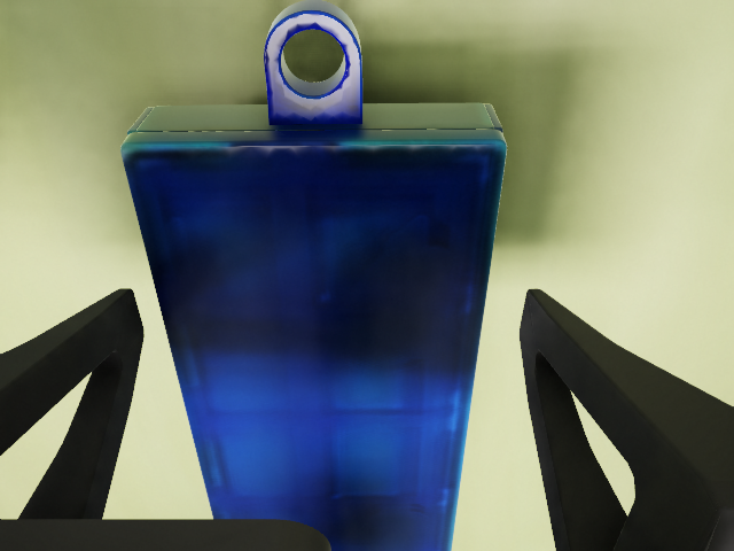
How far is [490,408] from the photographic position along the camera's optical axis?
0.233m

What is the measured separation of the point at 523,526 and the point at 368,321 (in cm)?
17.2

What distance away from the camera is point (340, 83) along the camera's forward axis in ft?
0.409

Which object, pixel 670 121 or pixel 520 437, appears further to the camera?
pixel 520 437

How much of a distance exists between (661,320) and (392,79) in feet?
0.383

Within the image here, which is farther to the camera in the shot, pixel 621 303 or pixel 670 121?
pixel 621 303

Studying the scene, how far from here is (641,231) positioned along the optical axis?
18.7cm

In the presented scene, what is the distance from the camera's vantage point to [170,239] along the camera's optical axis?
0.137 meters

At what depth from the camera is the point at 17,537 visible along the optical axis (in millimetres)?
71

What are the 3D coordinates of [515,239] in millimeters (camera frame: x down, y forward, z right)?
(-10, 189, 43)

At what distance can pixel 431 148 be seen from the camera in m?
0.124

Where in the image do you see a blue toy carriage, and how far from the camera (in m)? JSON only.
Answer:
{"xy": [288, 406], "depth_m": 0.168}

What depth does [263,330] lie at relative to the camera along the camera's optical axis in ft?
0.500

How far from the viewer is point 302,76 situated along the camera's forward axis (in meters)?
0.160

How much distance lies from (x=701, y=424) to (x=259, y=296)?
0.091m

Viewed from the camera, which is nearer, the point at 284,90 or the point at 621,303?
the point at 284,90

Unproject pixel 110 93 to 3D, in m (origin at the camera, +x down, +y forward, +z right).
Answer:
(-0.045, 0.162, -0.063)

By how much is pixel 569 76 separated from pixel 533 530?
0.199 metres
